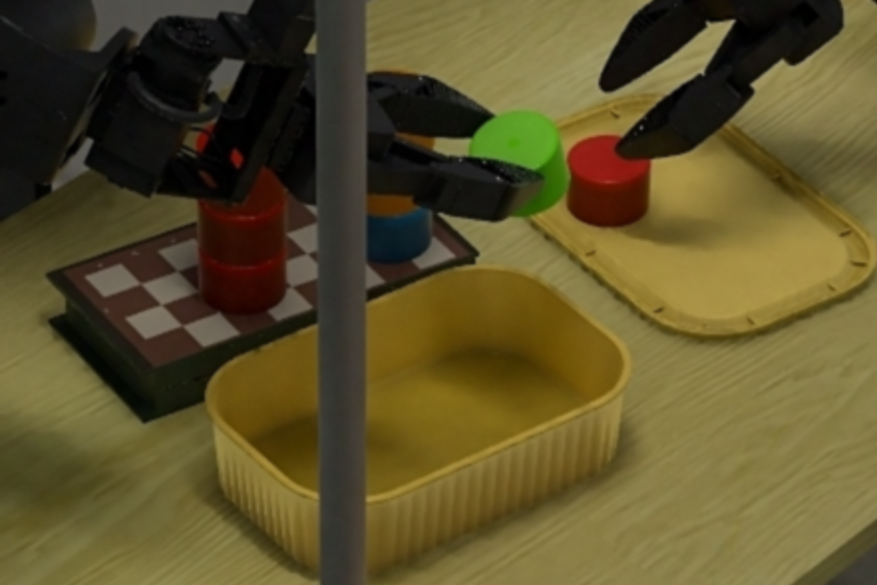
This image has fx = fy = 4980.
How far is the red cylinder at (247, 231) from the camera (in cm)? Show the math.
Real span ≈ 5.3 cm
Edge pixels: (198, 234), (285, 230)
Apparent span = √((285 - 198)² + (234 - 230)²) = 87 px
Depth = focal length · real span / apparent span = 4980 · 5.3 / 87 = 303.4 cm
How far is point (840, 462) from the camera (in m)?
3.005
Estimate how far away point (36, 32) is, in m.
2.714
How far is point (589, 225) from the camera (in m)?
3.184
